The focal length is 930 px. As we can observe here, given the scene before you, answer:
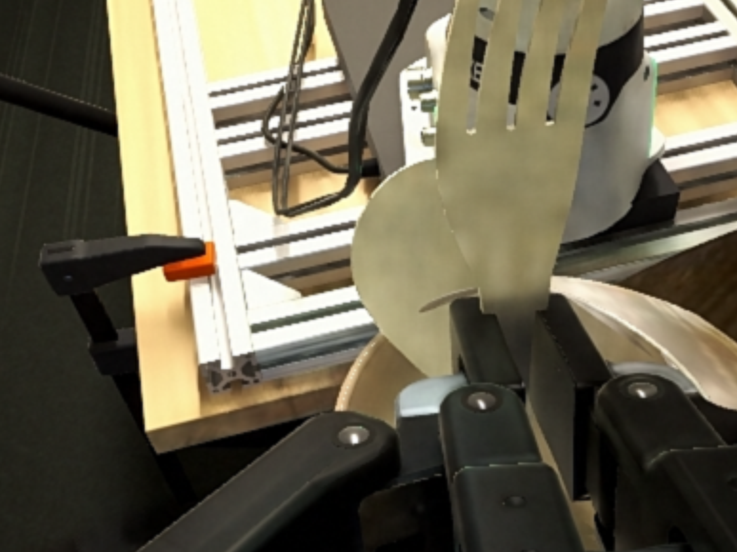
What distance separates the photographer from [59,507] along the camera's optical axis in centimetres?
145.8

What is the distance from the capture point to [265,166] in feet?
2.529

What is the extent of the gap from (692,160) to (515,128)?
22.99 inches

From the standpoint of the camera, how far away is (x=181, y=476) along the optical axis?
87.1 cm

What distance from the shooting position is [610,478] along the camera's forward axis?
0.131 meters

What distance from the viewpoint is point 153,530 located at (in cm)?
141.8

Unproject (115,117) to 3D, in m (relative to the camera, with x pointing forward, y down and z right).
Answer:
(0.880, -0.149, -0.238)

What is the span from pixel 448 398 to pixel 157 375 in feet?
1.803

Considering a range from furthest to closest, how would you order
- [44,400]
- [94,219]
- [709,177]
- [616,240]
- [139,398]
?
[94,219] > [44,400] > [139,398] > [709,177] > [616,240]

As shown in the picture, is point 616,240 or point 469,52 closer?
point 469,52

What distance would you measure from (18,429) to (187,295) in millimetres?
1006

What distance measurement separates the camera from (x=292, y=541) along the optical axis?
4.28 inches

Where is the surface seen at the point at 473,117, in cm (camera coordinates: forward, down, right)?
(57.9, -9.8, 6.5)

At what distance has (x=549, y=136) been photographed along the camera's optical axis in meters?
0.153

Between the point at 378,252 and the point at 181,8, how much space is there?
757 millimetres

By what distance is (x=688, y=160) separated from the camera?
691 mm

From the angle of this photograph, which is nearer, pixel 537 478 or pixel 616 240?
pixel 537 478
